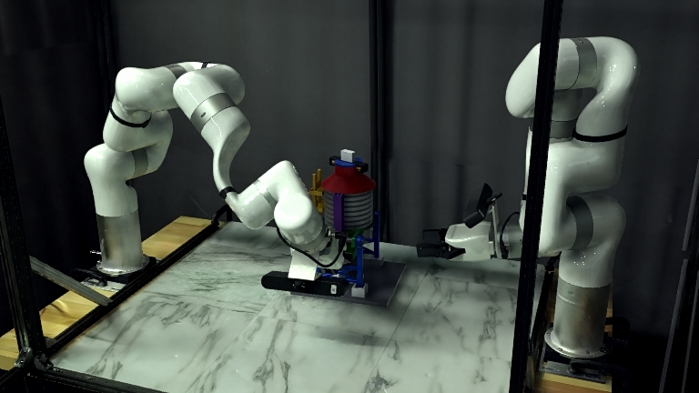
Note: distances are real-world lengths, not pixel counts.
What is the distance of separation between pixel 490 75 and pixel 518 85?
52.1cm

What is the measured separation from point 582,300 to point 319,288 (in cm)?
49.9

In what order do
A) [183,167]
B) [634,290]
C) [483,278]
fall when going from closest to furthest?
[483,278] < [634,290] < [183,167]

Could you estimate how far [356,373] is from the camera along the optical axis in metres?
1.35

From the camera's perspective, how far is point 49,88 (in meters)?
1.98

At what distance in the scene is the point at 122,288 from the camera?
1.64 m

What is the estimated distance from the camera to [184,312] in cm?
156.9

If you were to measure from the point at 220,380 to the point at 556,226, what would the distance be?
0.68 meters

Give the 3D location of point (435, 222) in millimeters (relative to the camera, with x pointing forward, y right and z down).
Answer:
(2004, 244, 74)

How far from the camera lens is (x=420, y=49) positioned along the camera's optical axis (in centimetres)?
184.8

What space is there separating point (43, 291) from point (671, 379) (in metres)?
1.79

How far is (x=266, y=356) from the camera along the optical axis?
140.7cm

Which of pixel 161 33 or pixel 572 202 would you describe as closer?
pixel 572 202

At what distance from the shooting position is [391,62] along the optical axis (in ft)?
6.18

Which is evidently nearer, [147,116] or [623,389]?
[623,389]

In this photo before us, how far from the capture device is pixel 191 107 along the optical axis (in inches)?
53.24

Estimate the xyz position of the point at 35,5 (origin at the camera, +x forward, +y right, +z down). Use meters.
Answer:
(1.897, -0.843, -0.513)
